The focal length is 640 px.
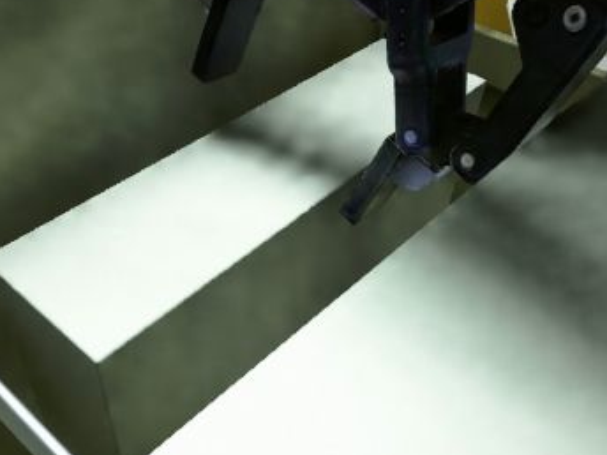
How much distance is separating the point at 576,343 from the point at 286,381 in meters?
0.055

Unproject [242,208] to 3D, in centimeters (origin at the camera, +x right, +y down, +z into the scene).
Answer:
(-2.3, -0.7, 23.6)

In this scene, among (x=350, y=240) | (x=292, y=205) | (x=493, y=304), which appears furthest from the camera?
(x=350, y=240)

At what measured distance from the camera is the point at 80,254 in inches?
8.34

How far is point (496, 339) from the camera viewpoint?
12.1 centimetres

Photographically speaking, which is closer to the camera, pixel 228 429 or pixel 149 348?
pixel 228 429

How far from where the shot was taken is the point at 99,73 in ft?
0.805

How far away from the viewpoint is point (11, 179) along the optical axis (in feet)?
0.772

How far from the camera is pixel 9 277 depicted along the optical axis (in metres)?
0.202

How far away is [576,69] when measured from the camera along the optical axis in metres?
0.166

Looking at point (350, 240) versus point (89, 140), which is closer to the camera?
point (89, 140)

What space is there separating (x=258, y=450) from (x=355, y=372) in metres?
0.023

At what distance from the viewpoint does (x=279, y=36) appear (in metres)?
0.323

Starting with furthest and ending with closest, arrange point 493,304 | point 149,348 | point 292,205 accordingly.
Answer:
point 292,205 > point 149,348 > point 493,304

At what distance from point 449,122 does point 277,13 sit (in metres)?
0.144

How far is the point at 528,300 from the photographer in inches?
5.09

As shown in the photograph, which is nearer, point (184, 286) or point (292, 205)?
point (184, 286)

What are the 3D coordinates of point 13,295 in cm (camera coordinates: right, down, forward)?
(-9.4, 2.2, 20.3)

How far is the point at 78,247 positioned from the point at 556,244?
5.87 inches

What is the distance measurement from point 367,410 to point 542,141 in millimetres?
99

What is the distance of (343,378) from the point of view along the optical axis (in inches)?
4.39

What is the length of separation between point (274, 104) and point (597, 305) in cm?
19.0

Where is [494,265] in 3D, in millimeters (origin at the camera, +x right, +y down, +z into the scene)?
(40, 8, 136)
